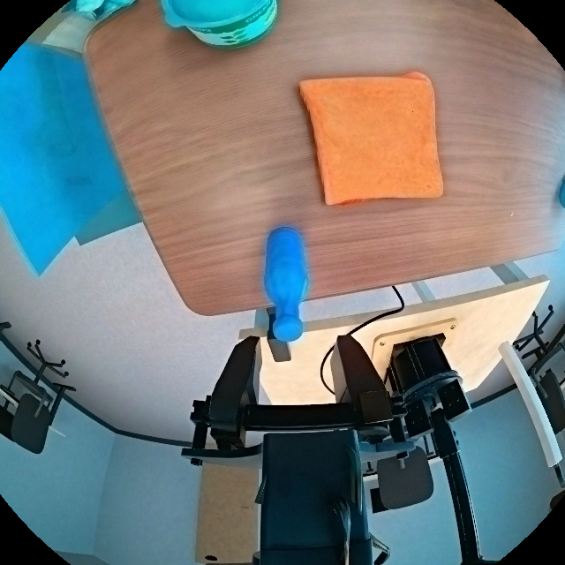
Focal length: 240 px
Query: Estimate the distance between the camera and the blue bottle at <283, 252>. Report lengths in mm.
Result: 176 mm
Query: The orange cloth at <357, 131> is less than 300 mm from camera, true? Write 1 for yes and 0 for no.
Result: 1
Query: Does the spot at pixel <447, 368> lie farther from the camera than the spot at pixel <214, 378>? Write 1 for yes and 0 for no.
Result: 0
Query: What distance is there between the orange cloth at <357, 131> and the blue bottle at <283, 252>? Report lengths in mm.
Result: 107 mm
